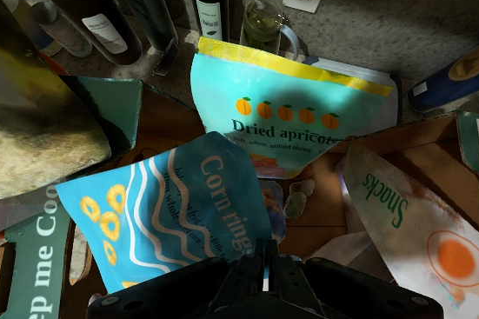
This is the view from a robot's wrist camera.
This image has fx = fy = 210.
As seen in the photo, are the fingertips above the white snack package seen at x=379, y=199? No.
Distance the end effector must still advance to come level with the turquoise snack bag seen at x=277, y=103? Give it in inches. 3.9 in.
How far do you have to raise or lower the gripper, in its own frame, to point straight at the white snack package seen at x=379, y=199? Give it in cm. Up 3.2 cm.
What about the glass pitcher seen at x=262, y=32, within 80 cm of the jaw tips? Yes.
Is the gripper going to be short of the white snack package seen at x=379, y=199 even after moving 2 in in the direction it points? Yes.
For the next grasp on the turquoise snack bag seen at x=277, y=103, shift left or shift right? Right.
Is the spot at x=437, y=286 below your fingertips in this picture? Yes.
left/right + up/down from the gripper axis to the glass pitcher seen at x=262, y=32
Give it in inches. Left 0.4 in, then up 13.2 in.
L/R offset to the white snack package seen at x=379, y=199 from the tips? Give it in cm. Right 13.9 cm.
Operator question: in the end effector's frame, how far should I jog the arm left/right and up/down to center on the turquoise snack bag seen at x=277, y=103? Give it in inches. Right 0.5 in, then up 6.1 in.
